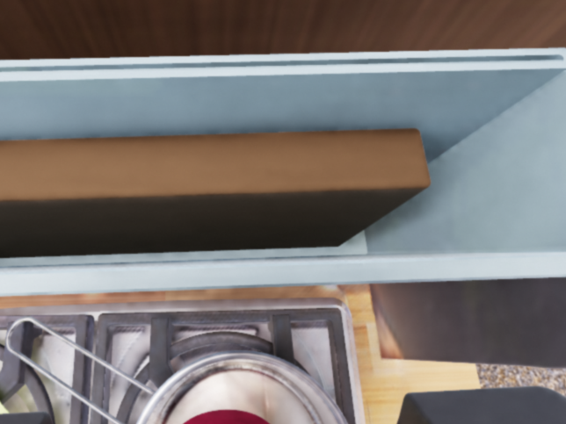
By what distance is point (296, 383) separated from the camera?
18.8 centimetres

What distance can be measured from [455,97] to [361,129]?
26 mm

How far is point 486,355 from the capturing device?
15.3cm

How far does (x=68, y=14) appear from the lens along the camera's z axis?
23.3 centimetres

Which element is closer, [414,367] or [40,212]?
[40,212]

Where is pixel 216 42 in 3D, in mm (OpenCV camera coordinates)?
(-51, -127, 280)

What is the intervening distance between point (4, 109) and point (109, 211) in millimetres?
42

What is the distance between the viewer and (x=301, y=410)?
193 mm

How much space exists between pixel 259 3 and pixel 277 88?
0.188 metres

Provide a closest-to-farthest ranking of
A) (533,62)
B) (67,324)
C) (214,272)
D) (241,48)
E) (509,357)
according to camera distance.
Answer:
1. (214,272)
2. (533,62)
3. (509,357)
4. (67,324)
5. (241,48)

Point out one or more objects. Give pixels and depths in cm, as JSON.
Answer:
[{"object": "brown rectangular block", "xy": [177, 198], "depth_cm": 11.1}]

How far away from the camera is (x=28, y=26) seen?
0.236 m

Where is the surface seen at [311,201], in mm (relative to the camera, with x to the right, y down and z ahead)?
(8, -4, 126)

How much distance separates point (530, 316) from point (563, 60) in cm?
7.4

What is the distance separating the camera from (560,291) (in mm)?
123

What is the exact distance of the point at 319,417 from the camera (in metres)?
0.191

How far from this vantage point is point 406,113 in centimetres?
12.0

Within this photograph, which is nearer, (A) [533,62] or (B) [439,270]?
(B) [439,270]
